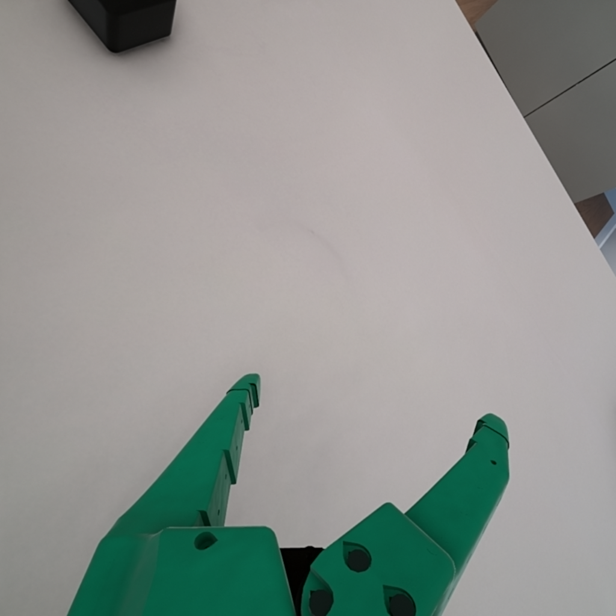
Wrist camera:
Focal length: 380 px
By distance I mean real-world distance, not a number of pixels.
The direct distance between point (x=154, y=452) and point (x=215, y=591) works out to 14.1 cm.
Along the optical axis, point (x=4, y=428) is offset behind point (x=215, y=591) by 10.0 cm.
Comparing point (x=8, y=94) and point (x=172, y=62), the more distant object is point (x=172, y=62).
